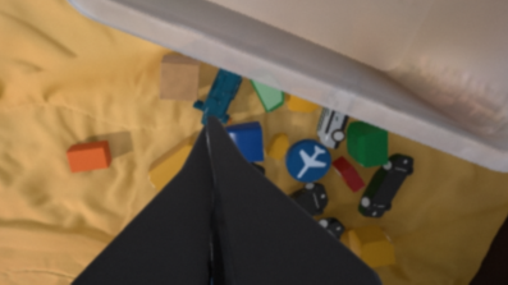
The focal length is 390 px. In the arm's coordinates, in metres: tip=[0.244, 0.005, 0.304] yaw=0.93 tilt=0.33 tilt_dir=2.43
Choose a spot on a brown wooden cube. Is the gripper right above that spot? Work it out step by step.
Brown wooden cube: at (177, 70)
Going straight down, the gripper lands at: (199, 39)
Error right in the image ≈ -0.017 m
Error up in the image ≈ -0.019 m
Image right, in the arm's axes = (cos(yaw), sin(yaw)) = (cos(0.93), sin(0.93)) = (0.598, 0.802)
Image up, in the arm's axes = (-sin(yaw), cos(yaw)) = (-0.802, 0.598)
Move = error right × image right + error up × image up = -0.017 × (0.598, 0.802) + (-0.019) × (-0.802, 0.598) = (0.005, -0.025) m
New position = tip + move = (0.244, 0.005) + (0.005, -0.025) = (0.249, -0.020) m
Distance to move = √(0.005² + (-0.025)²) = 0.025 m
Lined up (within 0.02 m)? 0.025 ≥ 0.02, so no
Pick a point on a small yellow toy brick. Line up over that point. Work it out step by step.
Small yellow toy brick: at (278, 143)
Going straight down, the gripper lands at: (199, 39)
Error right in the image ≈ 0.068 m
Error up in the image ≈ -0.088 m
Image right, in the arm's axes = (cos(yaw), sin(yaw)) = (cos(0.93), sin(0.93)) = (0.598, 0.802)
Image up, in the arm's axes = (-sin(yaw), cos(yaw)) = (-0.802, 0.598)
Move = error right × image right + error up × image up = 0.068 × (0.598, 0.802) + (-0.088) × (-0.802, 0.598) = (0.111, 0.002) m
New position = tip + move = (0.244, 0.005) + (0.111, 0.002) = (0.355, 0.007) m
Distance to move = √(0.111² + 0.002²) = 0.111 m
Lined up to begin with (within 0.02 m)? 0.111 ≥ 0.02, so no
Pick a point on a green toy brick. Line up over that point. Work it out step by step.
Green toy brick: at (360, 133)
Going straight down, the gripper lands at: (199, 39)
Error right in the image ≈ 0.133 m
Error up in the image ≈ -0.074 m
Image right, in the arm's axes = (cos(yaw), sin(yaw)) = (cos(0.93), sin(0.93)) = (0.598, 0.802)
Image up, in the arm's axes = (-sin(yaw), cos(yaw)) = (-0.802, 0.598)
Move = error right × image right + error up × image up = 0.133 × (0.598, 0.802) + (-0.074) × (-0.802, 0.598) = (0.139, 0.062) m
New position = tip + move = (0.244, 0.005) + (0.139, 0.062) = (0.383, 0.067) m
Distance to move = √(0.139² + 0.062²) = 0.152 m
Lined up to begin with (within 0.02 m)? 0.152 ≥ 0.02, so no
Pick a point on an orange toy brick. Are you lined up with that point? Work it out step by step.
Orange toy brick: at (101, 150)
Going straight down, the gripper lands at: (199, 39)
Error right in the image ≈ -0.083 m
Error up in the image ≈ -0.092 m
Image right, in the arm's axes = (cos(yaw), sin(yaw)) = (cos(0.93), sin(0.93)) = (0.598, 0.802)
Image up, in the arm's axes = (-sin(yaw), cos(yaw)) = (-0.802, 0.598)
Move = error right × image right + error up × image up = -0.083 × (0.598, 0.802) + (-0.092) × (-0.802, 0.598) = (0.024, -0.122) m
New position = tip + move = (0.244, 0.005) + (0.024, -0.122) = (0.268, -0.117) m
Distance to move = √(0.024² + (-0.122)²) = 0.124 m
Lined up (within 0.02 m)? 0.124 ≥ 0.02, so no
